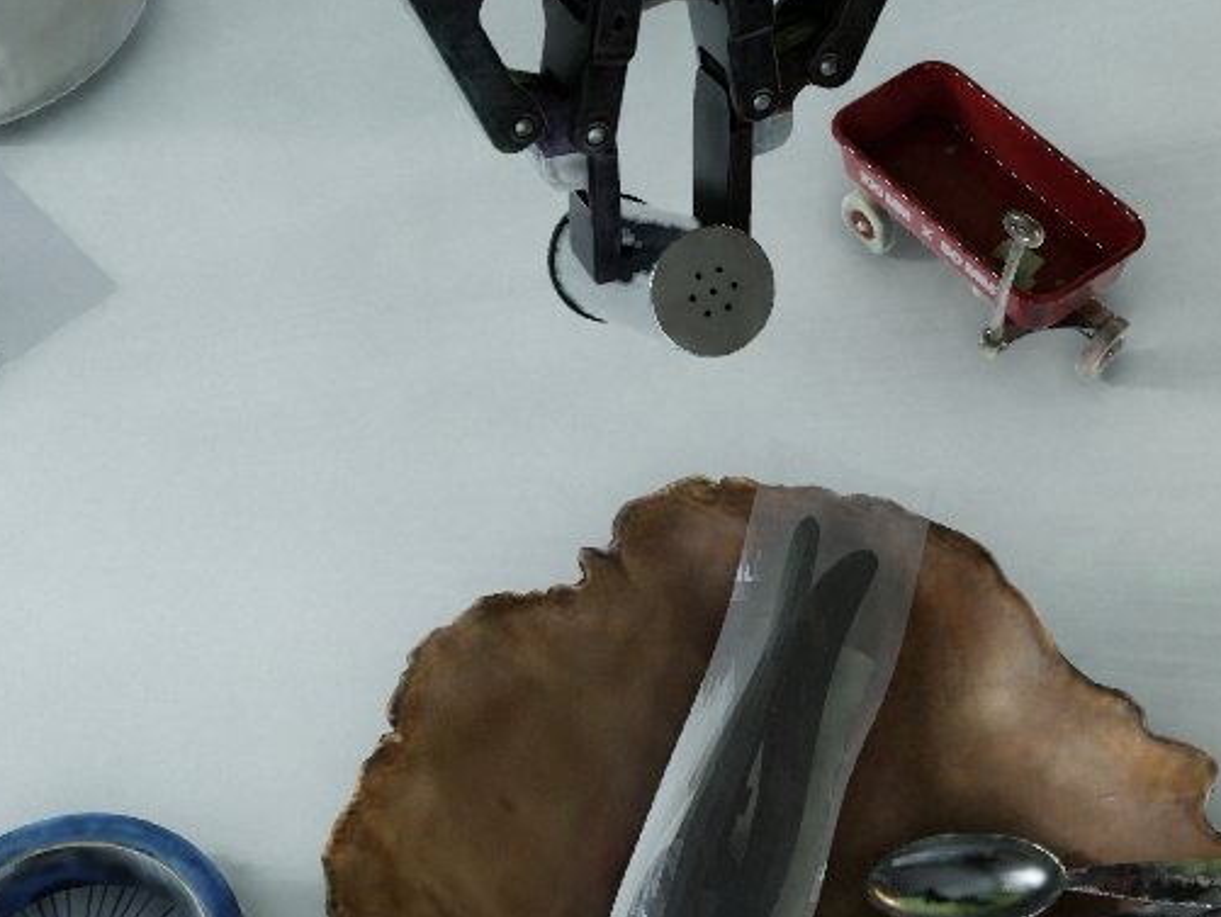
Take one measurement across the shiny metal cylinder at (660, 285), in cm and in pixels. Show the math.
Physical size ≈ 3.1 cm
Edge pixels: (644, 335), (684, 214)
Size in the image = √((684 − 644)² + (335 − 214)²) = 127 px
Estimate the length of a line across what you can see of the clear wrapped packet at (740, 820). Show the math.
Physical size ≈ 4.8 cm
Edge pixels: (656, 794), (829, 848)
Size in the image = √((829 − 656)² + (848 − 794)²) = 181 px
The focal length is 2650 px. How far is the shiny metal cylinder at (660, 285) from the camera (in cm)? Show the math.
Depth = focal length × physical size ÷ size in the image = 2650 × 3.1 ÷ 127 = 64.7 cm
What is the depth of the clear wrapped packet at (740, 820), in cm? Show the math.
Depth = focal length × physical size ÷ size in the image = 2650 × 4.8 ÷ 181 = 70.3 cm
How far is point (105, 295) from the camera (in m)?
0.87
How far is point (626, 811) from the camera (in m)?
0.72
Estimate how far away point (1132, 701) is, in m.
0.71
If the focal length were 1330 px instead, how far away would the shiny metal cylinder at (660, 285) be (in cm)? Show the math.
Depth = focal length × physical size ÷ size in the image = 1330 × 3.1 ÷ 127 = 32.5 cm
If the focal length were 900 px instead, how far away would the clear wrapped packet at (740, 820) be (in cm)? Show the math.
Depth = focal length × physical size ÷ size in the image = 900 × 4.8 ÷ 181 = 23.9 cm
